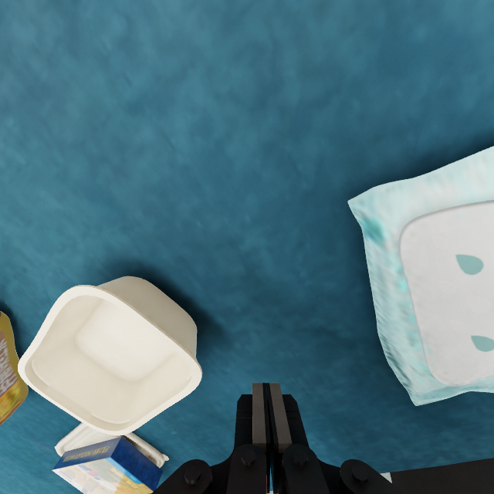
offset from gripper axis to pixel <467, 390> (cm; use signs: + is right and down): (15.8, 4.2)
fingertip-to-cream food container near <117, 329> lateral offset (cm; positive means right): -14.5
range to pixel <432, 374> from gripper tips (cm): 13.3
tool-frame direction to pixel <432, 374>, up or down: down
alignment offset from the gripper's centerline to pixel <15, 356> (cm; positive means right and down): (-29.5, 9.0)
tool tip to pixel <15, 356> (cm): 36.4
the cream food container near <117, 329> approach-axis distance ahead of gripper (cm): 15.2
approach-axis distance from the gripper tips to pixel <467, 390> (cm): 6.9
